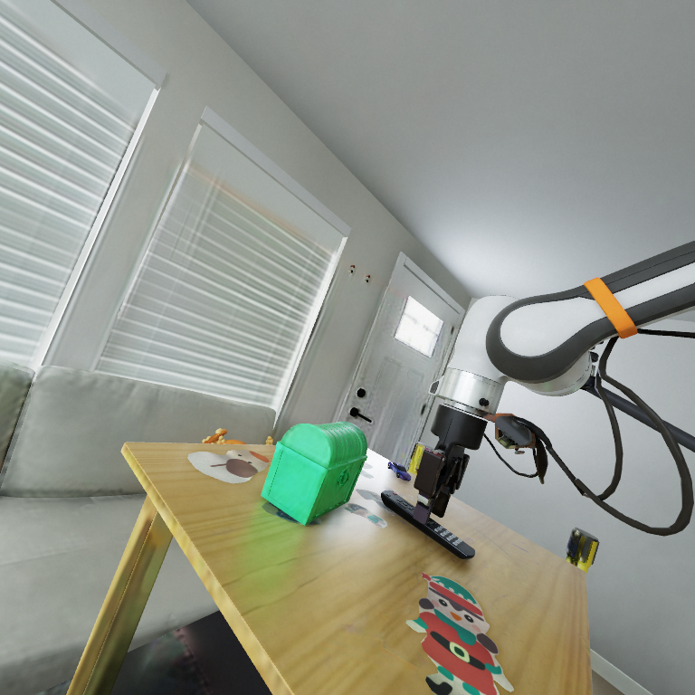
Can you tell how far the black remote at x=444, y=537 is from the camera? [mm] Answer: 447
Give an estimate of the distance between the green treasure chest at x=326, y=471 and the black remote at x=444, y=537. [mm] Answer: 220
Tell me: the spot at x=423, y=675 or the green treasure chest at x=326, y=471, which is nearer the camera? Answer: spot at x=423, y=675
